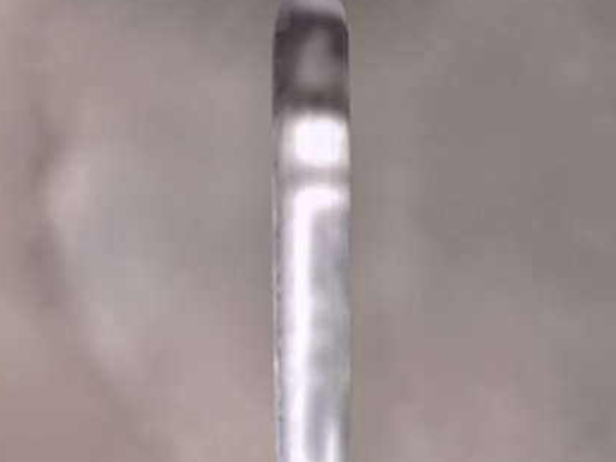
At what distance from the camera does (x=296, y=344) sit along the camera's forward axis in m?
0.10

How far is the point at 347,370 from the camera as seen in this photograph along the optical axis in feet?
0.33

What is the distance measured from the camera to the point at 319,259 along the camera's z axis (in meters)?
0.10

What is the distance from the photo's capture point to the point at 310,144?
0.10 metres

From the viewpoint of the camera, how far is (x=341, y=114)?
10.0 cm

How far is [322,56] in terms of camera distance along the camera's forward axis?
0.10 m

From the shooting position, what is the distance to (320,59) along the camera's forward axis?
98 mm

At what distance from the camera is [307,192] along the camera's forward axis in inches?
3.86

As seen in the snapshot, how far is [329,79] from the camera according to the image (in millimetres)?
98
